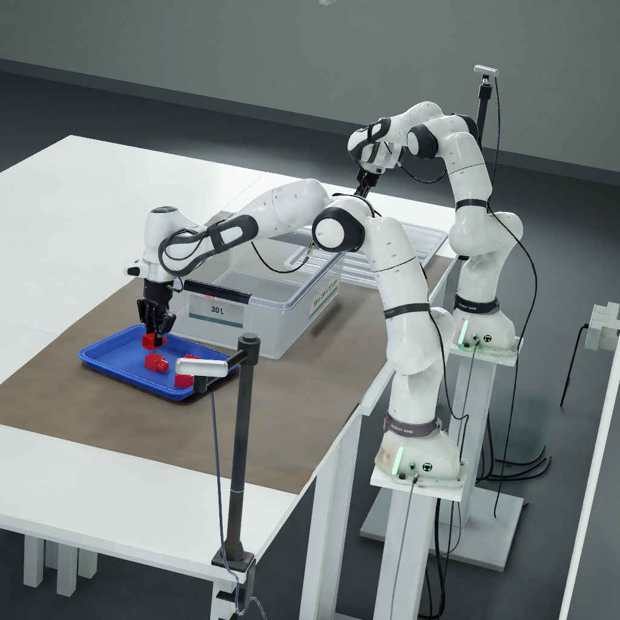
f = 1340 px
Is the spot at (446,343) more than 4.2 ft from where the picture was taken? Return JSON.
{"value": true}
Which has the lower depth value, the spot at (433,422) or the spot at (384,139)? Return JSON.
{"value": "spot at (433,422)"}
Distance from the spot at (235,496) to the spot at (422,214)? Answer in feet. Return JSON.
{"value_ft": 7}
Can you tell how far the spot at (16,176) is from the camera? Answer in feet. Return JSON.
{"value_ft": 15}
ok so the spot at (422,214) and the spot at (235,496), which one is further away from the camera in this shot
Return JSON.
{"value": "spot at (422,214)"}
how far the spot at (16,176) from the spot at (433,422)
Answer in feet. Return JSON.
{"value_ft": 7}
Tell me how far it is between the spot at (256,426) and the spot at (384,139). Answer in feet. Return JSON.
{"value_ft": 4}
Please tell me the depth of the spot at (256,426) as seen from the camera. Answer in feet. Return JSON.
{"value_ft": 10}
